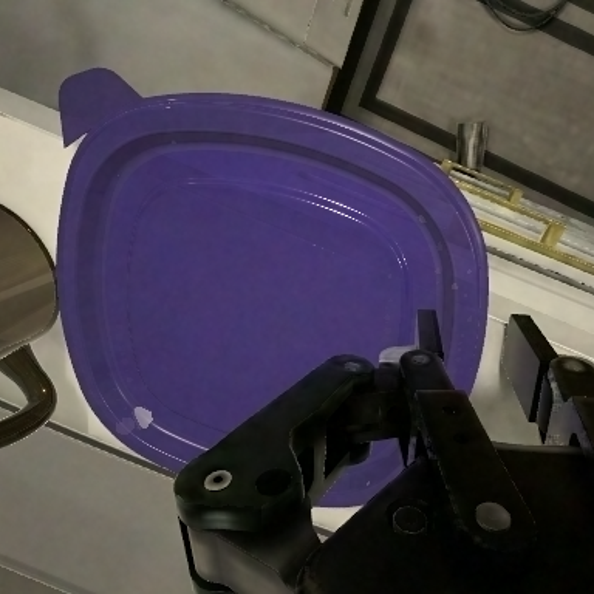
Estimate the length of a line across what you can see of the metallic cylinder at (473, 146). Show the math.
True size ≈ 6.3 cm
Endpoints: (456, 146), (485, 146)
Size in the image = 485 - 456 = 29 px
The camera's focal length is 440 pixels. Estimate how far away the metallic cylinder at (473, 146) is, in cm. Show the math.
Distance = focal length · true size / size in the image = 440 · 6.3 / 29 = 95.6 cm
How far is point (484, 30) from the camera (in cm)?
93.6
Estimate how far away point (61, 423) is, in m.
0.227
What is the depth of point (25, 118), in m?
0.180
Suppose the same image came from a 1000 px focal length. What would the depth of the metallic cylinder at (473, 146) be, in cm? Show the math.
Distance = focal length · true size / size in the image = 1000 · 6.3 / 29 = 217.2 cm
